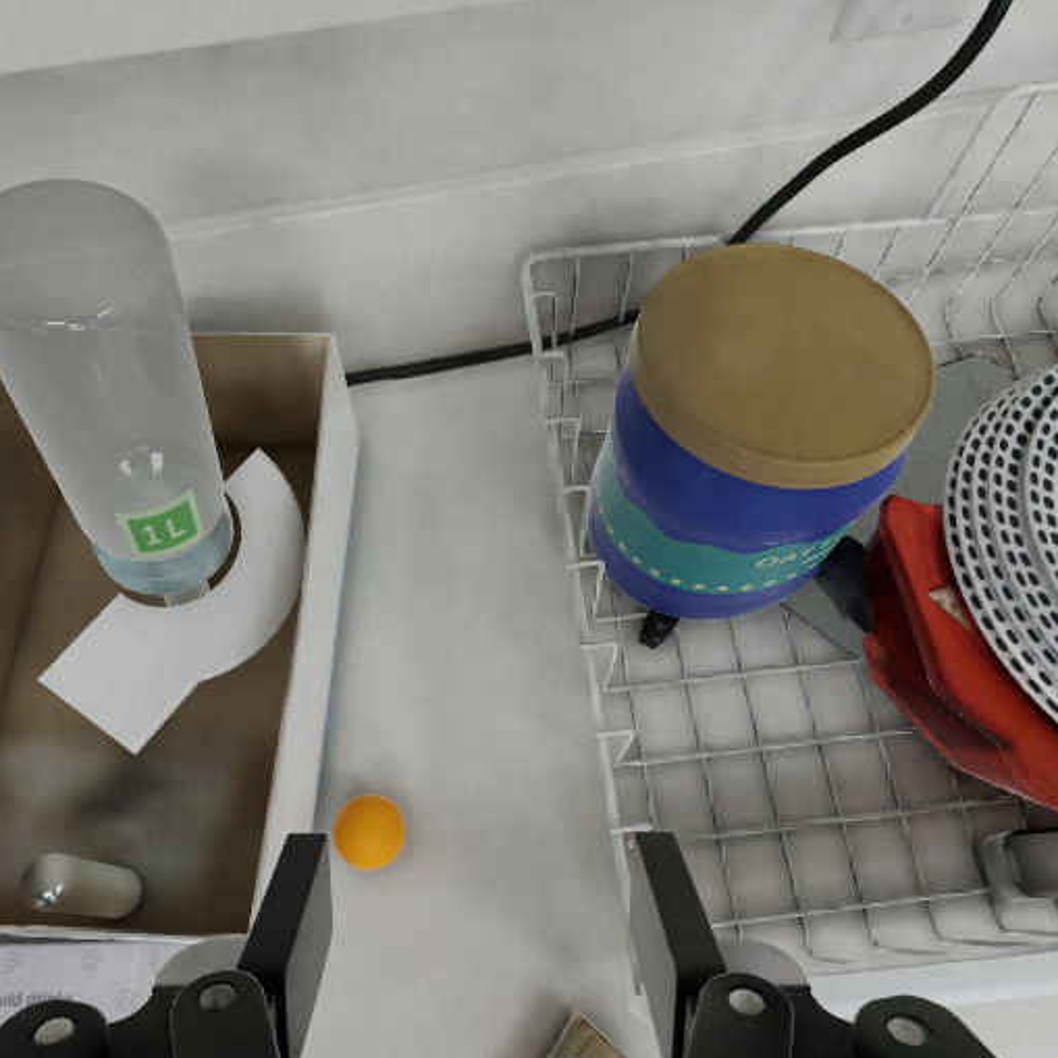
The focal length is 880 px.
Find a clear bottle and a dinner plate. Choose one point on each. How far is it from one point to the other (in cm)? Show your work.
Clear bottle: pixel (98, 425), depth ≈ 32.0 cm
Dinner plate: pixel (1015, 510), depth ≈ 48.7 cm
Offset across the image ≈ 43.4 cm
Depth offset = 48.7 - 32.0 = 16.7 cm
Total distance = √(offset across the image² + depth offset²) = √(43.4² + 16.7²) = 46.5 cm
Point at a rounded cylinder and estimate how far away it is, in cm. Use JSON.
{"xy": [57, 880], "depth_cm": 41.0}
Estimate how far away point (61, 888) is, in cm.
41.0
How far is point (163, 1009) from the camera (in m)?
0.120
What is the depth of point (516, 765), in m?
0.522
